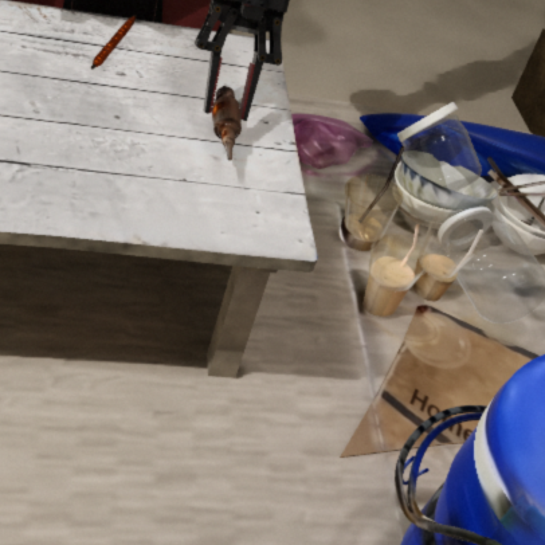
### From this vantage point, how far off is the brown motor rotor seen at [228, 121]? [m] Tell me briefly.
Roughly 1.07 meters from the viewpoint.

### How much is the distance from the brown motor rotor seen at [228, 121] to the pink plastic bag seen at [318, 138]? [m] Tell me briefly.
Approximately 0.54 meters.

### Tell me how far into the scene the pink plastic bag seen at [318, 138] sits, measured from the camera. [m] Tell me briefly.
About 1.59 meters.

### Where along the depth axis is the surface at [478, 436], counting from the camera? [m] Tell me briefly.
Close to 0.83 meters.

